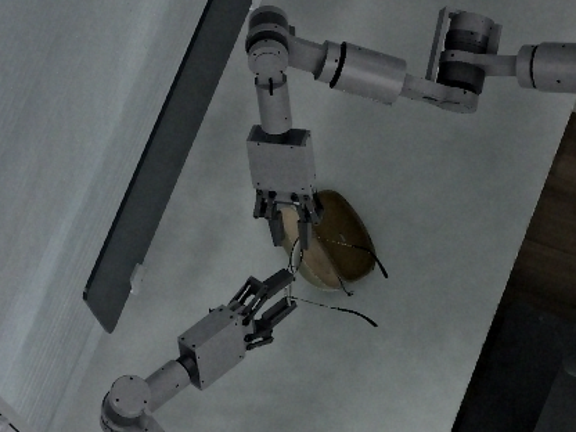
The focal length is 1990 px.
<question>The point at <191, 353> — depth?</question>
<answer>2.94 m.</answer>
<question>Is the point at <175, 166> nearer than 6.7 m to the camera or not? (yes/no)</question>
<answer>Yes.</answer>
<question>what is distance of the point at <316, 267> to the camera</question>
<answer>3.32 m.</answer>
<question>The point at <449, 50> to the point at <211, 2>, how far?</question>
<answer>0.47 m.</answer>
